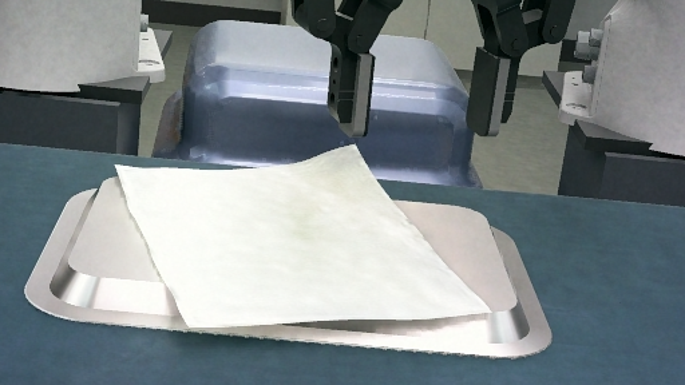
[request] How far off is the white sheet at (x=343, y=246) from whoever took this picture?
[reply] Approx. 0.683m
[request] Compare the depth of the surface at (x=84, y=36) and the surface at (x=278, y=376); which is closer to the camera?
[reply] The surface at (x=278, y=376)
[request] What's the camera's distance to the surface at (x=301, y=349)?
[reply] Approx. 0.606m
